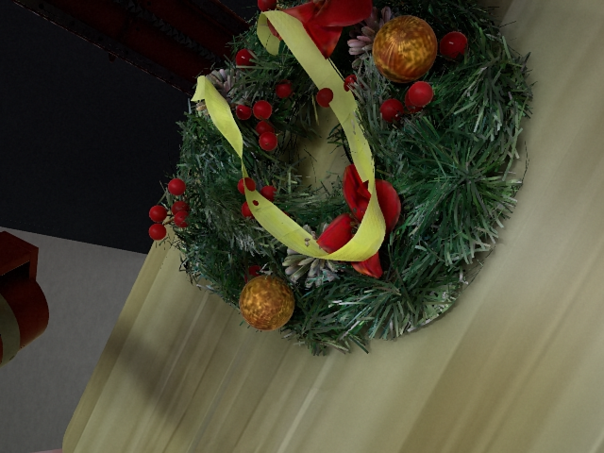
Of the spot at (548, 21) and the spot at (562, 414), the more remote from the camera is the spot at (548, 21).
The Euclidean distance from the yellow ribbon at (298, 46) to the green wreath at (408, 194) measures 140 millimetres.
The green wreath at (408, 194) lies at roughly 327 millimetres from the camera.
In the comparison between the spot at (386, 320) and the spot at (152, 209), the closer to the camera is the spot at (386, 320).
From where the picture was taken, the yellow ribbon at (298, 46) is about 372 millimetres away.
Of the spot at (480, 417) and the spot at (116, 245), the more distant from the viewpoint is the spot at (116, 245).
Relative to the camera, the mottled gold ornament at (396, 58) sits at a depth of 304 millimetres.
